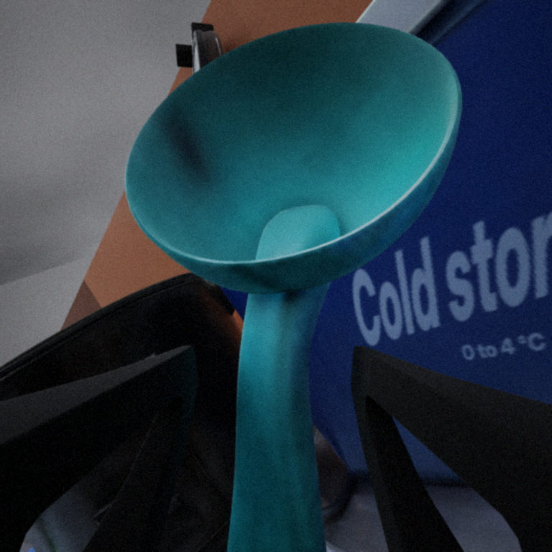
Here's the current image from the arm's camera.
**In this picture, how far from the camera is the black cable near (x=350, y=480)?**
36.5 cm.

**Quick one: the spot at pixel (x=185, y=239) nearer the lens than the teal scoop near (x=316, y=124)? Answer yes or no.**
Yes.

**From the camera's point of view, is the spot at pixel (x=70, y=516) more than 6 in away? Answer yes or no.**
Yes.

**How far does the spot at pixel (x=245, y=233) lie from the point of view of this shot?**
13.2 cm.

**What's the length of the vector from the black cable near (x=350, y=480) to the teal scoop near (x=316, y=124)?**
38.0 cm.

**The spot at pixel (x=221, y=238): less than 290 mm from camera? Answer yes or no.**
Yes.

